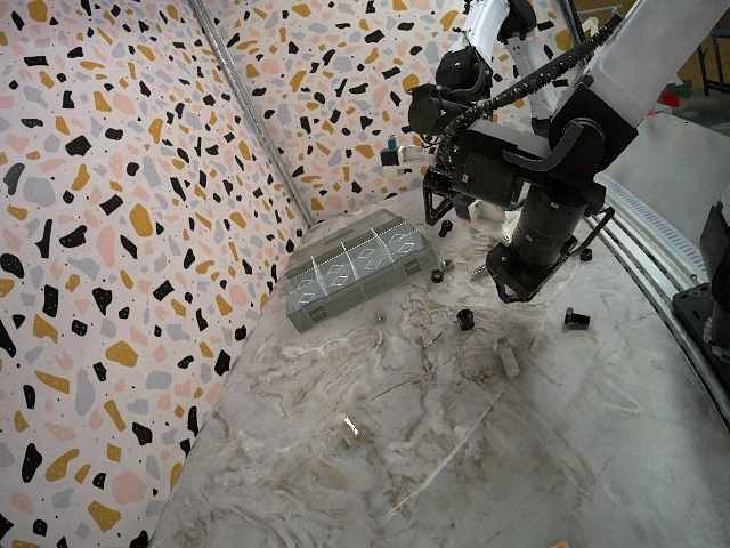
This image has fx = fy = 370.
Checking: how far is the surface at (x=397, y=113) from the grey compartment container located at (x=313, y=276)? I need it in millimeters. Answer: 617 mm
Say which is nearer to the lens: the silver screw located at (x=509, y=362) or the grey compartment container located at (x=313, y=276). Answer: the silver screw
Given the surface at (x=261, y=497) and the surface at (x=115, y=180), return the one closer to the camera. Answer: the surface at (x=261, y=497)
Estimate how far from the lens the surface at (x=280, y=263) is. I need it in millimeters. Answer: 1049 mm
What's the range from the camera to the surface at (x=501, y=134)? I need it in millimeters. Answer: 297 mm
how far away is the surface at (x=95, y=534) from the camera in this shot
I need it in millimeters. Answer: 321 mm
